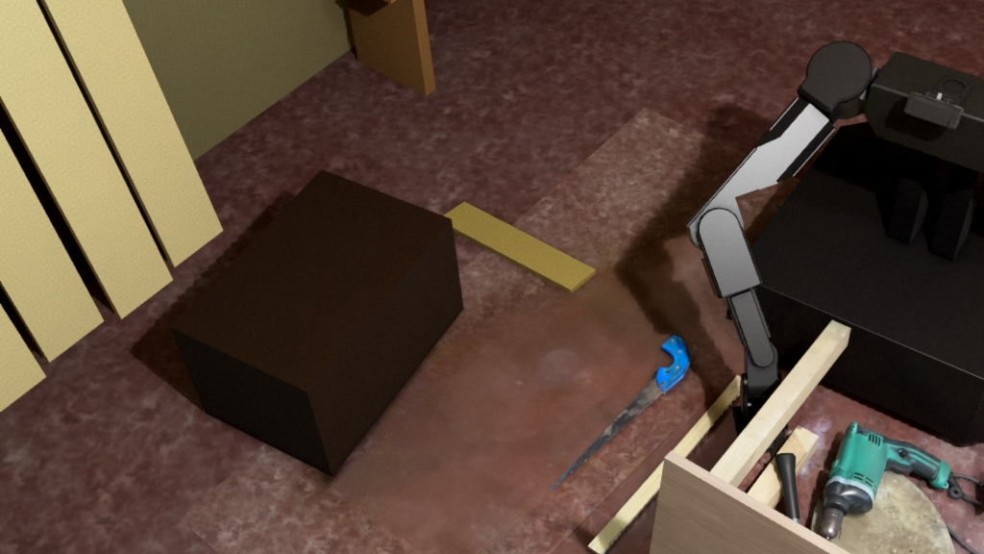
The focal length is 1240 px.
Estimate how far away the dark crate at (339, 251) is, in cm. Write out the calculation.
Physical size ≈ 62.1 cm
Edge pixels: (232, 426), (407, 202)
Size in pixels = sqrt((407 - 232)^2 + (426 - 202)^2) = 284 px
Depth = focal length * physical size / size in pixels = 1240 * 62.1 / 284 = 271.1 cm
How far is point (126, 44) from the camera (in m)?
2.771
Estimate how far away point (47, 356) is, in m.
2.891
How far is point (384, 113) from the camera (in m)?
3.423
